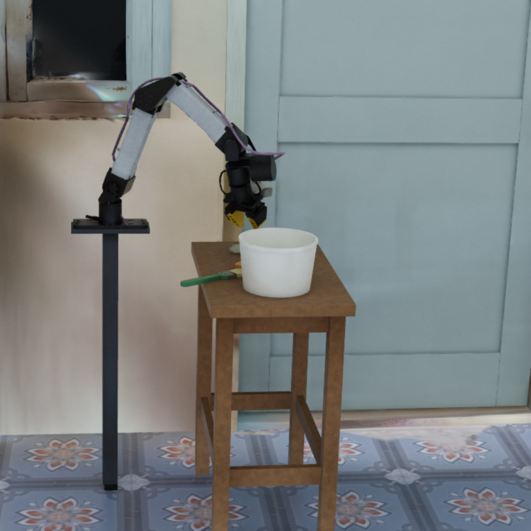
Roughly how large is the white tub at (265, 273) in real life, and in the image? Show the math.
Actual size ≈ 18.1 cm
Edge pixels: (241, 262), (313, 262)
Apparent size = 313 - 241 = 72 px
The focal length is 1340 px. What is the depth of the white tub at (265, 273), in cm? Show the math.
Distance from the camera = focal length · actual size / apparent size = 1340 · 18.1 / 72 = 336.9 cm
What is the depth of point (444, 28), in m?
4.075
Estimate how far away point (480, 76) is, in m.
4.133
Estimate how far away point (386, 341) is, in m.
4.346
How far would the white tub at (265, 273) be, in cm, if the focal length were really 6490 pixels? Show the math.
Distance from the camera = focal length · actual size / apparent size = 6490 · 18.1 / 72 = 1631.5 cm
